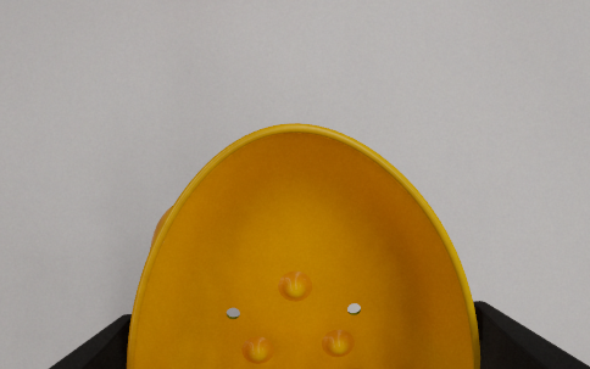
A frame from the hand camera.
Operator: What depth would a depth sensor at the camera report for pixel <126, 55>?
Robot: 12.2 inches
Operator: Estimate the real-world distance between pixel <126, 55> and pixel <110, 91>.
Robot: 1.0 inches
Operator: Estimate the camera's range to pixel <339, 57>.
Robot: 11.8 inches
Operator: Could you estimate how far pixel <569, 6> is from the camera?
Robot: 11.6 inches
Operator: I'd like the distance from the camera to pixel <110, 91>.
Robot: 12.0 inches
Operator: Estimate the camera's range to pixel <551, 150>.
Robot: 10.9 inches
